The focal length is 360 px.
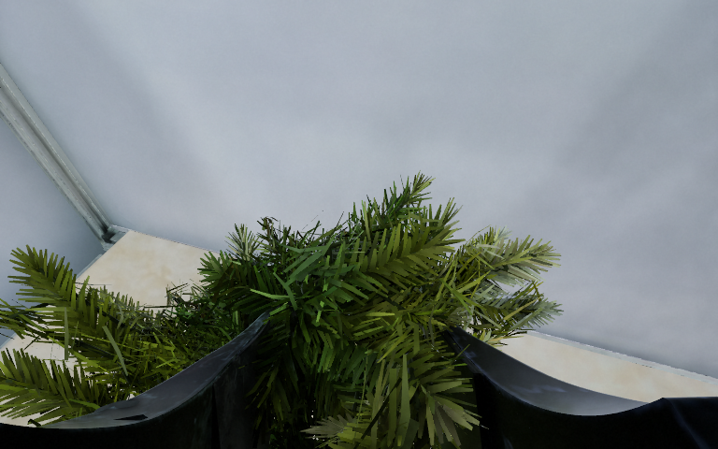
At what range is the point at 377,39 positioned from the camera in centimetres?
30.4

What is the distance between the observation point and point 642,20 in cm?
24.2

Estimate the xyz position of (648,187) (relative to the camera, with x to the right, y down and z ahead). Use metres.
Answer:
(0.256, -0.033, 0.317)

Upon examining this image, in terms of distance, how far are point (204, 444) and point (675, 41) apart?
13.59 inches

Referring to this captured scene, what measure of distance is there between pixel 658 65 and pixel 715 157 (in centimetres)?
9.6

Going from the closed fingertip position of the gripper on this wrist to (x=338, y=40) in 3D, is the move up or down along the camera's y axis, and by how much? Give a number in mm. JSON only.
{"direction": "up", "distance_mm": 191}

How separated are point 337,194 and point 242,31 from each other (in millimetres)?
197

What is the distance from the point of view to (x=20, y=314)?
0.432ft

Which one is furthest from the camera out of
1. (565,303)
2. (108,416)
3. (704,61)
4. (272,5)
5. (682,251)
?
(565,303)

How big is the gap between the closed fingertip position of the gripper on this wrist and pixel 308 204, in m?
0.34

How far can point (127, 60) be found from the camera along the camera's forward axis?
404 mm

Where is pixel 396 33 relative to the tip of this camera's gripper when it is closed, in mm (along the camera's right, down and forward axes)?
(35, -188, 156)

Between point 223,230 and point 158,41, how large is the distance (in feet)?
0.94

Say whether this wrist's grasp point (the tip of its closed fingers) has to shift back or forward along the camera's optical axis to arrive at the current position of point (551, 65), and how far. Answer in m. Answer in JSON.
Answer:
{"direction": "forward", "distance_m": 0.137}

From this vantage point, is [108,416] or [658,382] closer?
[108,416]

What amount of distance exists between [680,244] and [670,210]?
0.04 m

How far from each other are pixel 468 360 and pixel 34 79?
64.0 centimetres

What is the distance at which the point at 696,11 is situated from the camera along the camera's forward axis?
231 mm

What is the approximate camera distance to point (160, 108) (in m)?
0.44

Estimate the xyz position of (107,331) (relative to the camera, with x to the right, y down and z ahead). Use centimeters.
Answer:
(-9.8, 4.2, 13.9)

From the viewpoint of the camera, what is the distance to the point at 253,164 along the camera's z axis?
1.487 feet

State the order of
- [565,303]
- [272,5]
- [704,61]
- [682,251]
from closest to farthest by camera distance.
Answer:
1. [704,61]
2. [272,5]
3. [682,251]
4. [565,303]

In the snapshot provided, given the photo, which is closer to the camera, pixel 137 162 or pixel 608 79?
pixel 608 79

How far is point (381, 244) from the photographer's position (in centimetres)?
10.4

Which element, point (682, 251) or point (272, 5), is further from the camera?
point (682, 251)

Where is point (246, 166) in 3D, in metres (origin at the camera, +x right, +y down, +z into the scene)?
(-0.145, -0.074, 0.461)

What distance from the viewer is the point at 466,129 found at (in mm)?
333
